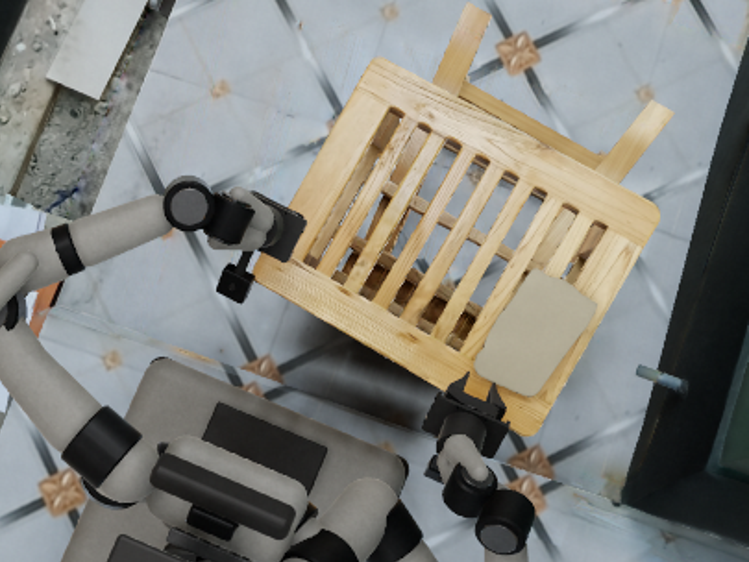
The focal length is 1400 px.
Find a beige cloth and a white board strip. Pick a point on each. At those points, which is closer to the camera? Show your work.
Beige cloth: pixel (542, 322), depth ~ 197.5 cm
White board strip: pixel (97, 52), depth ~ 275.5 cm
Depths: 197.5 < 275.5
Answer: beige cloth
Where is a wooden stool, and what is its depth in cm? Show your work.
Pixel: (598, 272)
Opposite edges: (389, 358), (520, 131)
Size in the image = sqrt((520 - 389)**2 + (358 - 131)**2) = 262 px
Real size ~ 37.5 cm
Distance from the camera = focal length * real size / size in the image = 1400 * 37.5 / 262 = 200.4 cm
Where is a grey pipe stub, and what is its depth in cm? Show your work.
Pixel: (681, 383)
Opposite edges: (636, 369), (687, 387)
Size in the image = sqrt((687 - 636)**2 + (387 - 369)**2) = 54 px
Real size ~ 9.3 cm
Distance from the camera = focal length * real size / size in the image = 1400 * 9.3 / 54 = 241.1 cm
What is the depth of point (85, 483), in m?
1.792
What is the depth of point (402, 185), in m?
2.010
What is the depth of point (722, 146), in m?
2.645
